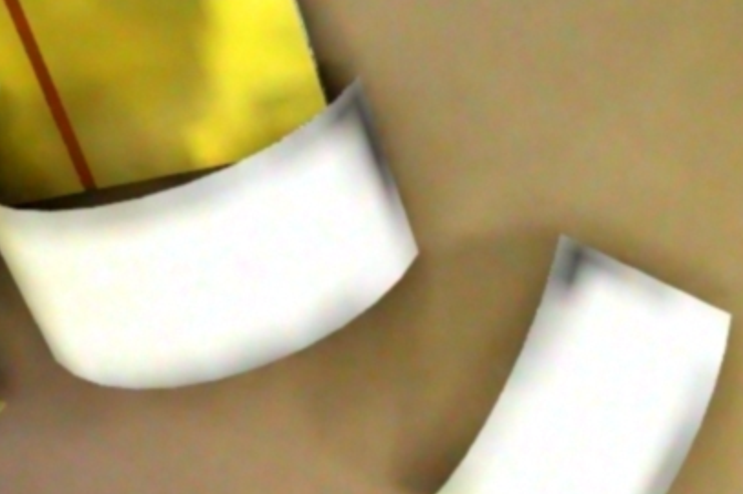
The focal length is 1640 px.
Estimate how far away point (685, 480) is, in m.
0.170
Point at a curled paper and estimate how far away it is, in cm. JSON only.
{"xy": [150, 265], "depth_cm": 13.6}
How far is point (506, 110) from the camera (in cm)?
14.5
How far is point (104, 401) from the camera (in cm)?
16.3
